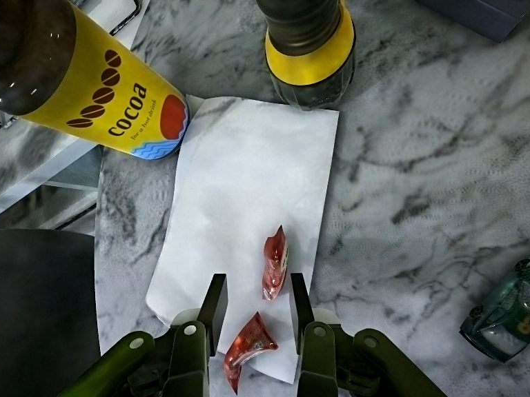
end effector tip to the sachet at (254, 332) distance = 6.4 centimeters
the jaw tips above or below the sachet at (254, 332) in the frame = above
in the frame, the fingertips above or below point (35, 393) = above
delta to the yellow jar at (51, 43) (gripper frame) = 11.1 centimeters to the left, 13.6 centimeters up, 2.3 centimeters forward
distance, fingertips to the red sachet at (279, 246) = 4.4 centimeters
